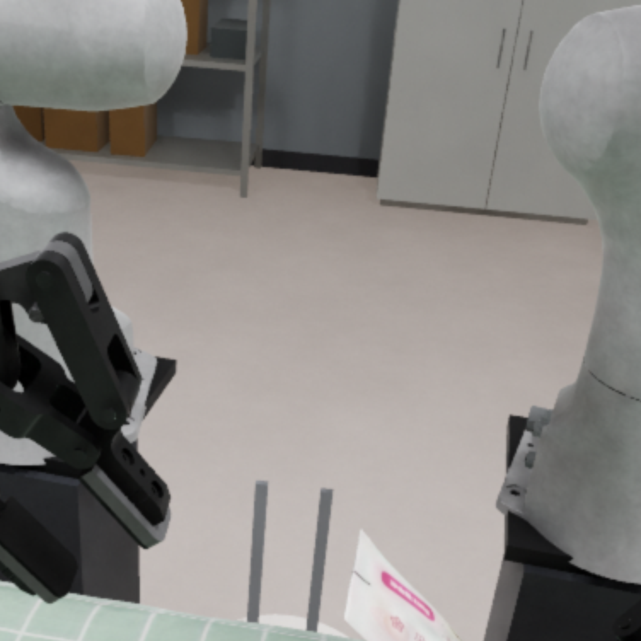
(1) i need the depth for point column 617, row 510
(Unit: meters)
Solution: 0.675
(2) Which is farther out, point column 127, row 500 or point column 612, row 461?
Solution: point column 612, row 461
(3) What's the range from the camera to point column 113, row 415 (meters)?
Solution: 0.288
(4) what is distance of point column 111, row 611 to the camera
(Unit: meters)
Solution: 0.616
